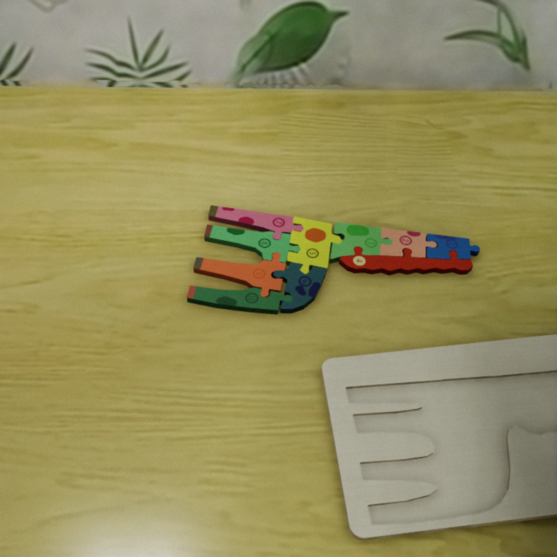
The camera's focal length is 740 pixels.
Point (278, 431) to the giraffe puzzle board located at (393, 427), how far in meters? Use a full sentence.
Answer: A string stretched from point (278, 431) to the giraffe puzzle board located at (393, 427) would measure 0.08 m.
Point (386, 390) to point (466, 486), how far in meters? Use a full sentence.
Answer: A string stretched from point (386, 390) to point (466, 486) would measure 0.09 m.
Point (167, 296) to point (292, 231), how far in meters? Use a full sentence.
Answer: A string stretched from point (167, 296) to point (292, 231) would measure 0.12 m.
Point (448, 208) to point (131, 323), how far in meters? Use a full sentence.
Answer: A string stretched from point (448, 208) to point (131, 323) would measure 0.29 m.
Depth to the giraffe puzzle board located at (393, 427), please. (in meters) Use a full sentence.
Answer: Relative to the camera, the giraffe puzzle board located at (393, 427) sits at a depth of 0.52 m.
